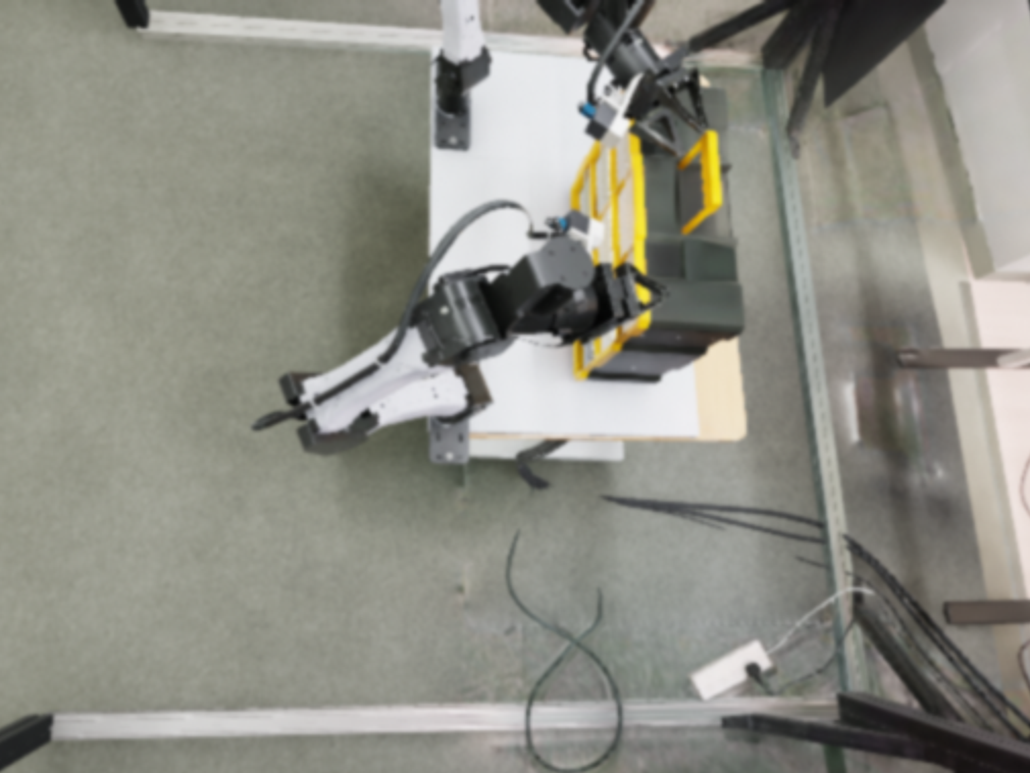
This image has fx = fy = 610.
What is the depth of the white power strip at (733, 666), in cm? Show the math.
Real span ≈ 22.4 cm
Edges: (693, 687), (764, 651)
Span in pixels = sqrt((764 - 693)^2 + (687 - 651)^2) = 80 px
Depth = focal length * real span / span in pixels = 610 * 22.4 / 80 = 170.8 cm
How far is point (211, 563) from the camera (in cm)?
159.2
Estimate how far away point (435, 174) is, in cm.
119.0
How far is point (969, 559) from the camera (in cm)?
180.5
